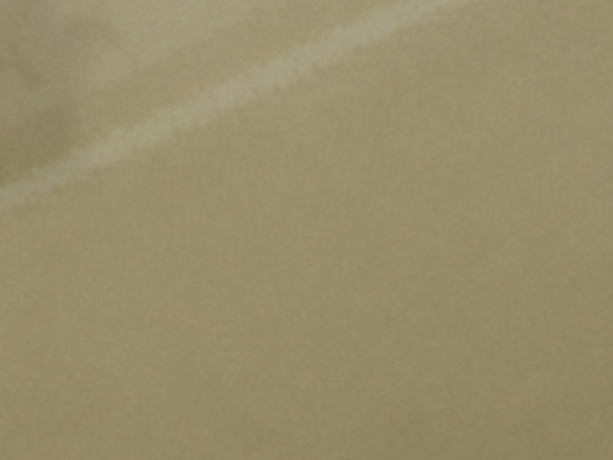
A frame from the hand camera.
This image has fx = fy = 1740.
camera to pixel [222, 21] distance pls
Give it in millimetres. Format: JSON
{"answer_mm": 325}

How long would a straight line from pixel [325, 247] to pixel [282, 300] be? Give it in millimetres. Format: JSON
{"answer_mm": 16}

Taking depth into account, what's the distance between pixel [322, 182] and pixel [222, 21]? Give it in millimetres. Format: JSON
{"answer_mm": 40}

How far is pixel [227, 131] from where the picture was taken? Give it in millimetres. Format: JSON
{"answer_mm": 338}

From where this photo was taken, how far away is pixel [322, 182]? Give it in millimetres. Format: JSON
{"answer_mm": 343}

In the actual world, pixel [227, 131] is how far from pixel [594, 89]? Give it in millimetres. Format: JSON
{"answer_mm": 71}

